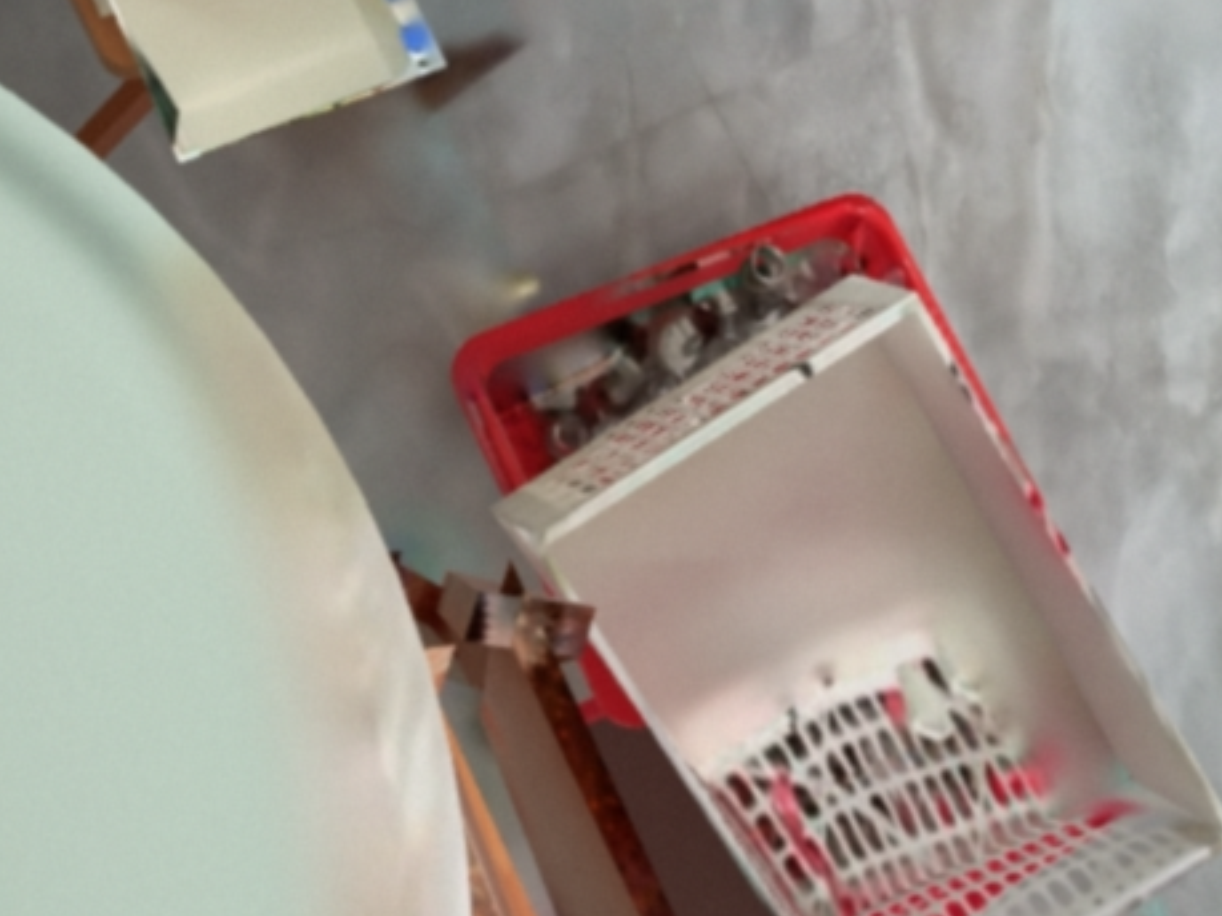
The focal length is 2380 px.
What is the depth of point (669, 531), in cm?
156.6
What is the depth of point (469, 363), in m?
1.616
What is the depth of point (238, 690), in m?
0.608
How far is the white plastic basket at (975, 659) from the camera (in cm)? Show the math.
Physical size ≈ 28.3 cm
Edge pixels: (688, 787), (1067, 544)
Size in pixels = √((1067 − 688)² + (787 − 544)²) = 450 px
Depth = focal length × physical size ÷ size in pixels = 2380 × 28.3 ÷ 450 = 149.7 cm
